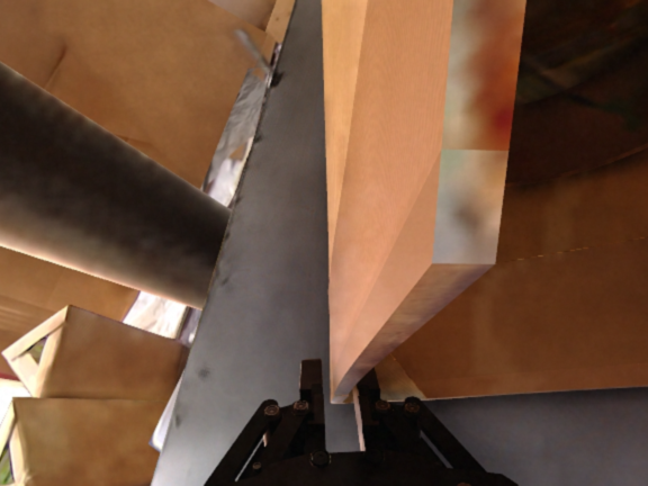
The direct distance between the surface at (x=449, y=326) and the surface at (x=55, y=280) works out to 1.499 meters.
Along the depth axis, the surface at (x=113, y=62) lies beyond the surface at (x=452, y=327) by 1.265 meters.
The distance from the camera to the surface at (x=593, y=302) is 0.158 meters.
From where the picture was taken, the surface at (x=363, y=10) is about 0.084 meters away.
Seen from the camera, the surface at (x=449, y=326) lies at a depth of 0.179 meters.
